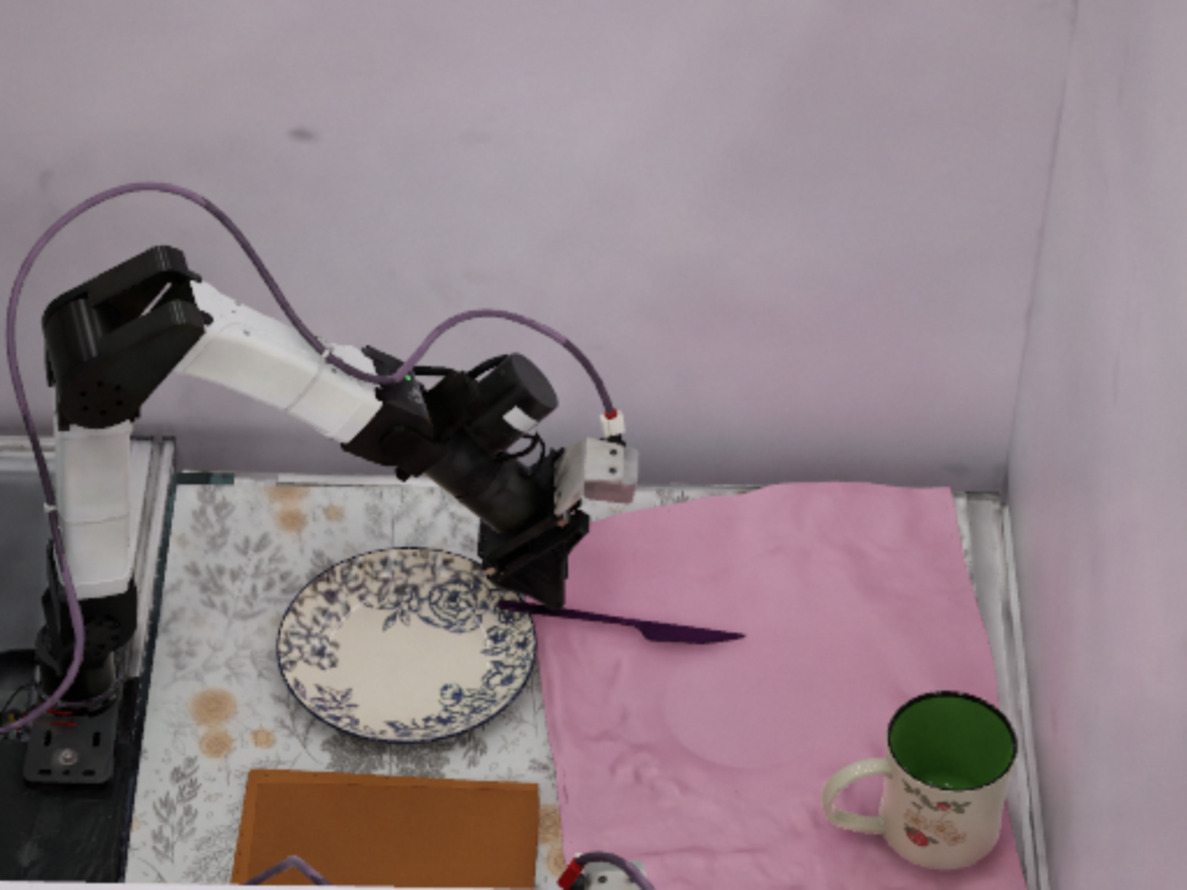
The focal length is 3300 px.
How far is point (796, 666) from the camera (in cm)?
278.0
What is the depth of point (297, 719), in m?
2.728
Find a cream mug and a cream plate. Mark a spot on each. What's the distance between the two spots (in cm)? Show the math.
Cream mug: pixel (958, 803), depth ~ 255.9 cm
Cream plate: pixel (448, 675), depth ~ 275.6 cm
Offset across the image ~ 41.4 cm
Depth offset = 275.6 - 255.9 = 19.7 cm
Distance = sqrt(offset across the image**2 + depth offset**2) = sqrt(41.4**2 + 19.7**2) = 45.8 cm
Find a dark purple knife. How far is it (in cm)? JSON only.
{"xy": [696, 638], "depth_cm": 279.1}
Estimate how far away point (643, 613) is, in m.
2.818
